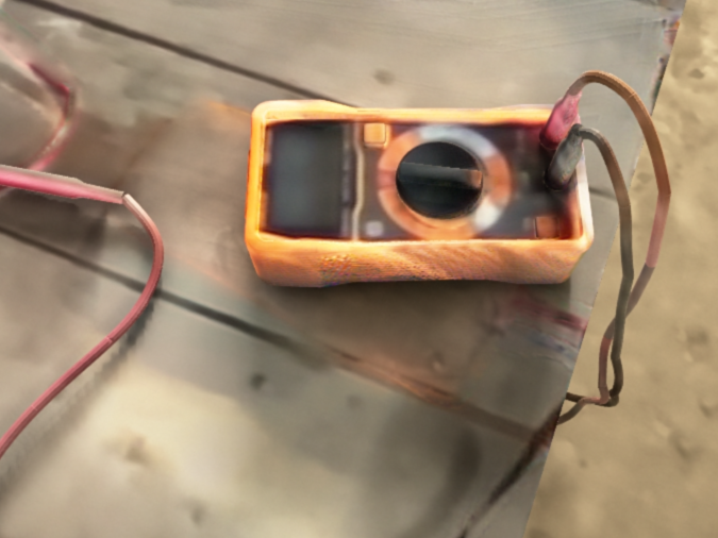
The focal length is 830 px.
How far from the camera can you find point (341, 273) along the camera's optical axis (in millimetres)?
327

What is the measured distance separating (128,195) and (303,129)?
0.263ft

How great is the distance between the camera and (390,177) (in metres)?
0.319

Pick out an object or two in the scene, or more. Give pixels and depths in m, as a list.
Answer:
- orange multimeter [499, 186]: 0.317 m

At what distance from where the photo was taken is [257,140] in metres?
0.322

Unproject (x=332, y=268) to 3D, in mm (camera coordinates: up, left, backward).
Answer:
(0, 10, -319)

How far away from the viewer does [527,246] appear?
30.5 centimetres

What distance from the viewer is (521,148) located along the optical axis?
32.4 cm

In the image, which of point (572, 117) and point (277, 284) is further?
point (277, 284)

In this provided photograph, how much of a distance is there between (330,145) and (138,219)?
3.41 inches

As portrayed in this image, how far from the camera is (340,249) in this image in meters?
0.305

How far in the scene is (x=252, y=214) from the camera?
0.311m

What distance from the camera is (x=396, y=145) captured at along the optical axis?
32.4 cm

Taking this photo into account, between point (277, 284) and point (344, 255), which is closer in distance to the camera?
point (344, 255)

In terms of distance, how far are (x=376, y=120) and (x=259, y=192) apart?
0.056m

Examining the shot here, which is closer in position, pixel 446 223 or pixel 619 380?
pixel 446 223

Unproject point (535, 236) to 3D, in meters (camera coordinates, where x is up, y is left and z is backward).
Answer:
(0.012, -0.066, -0.310)

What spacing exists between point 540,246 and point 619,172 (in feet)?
0.131
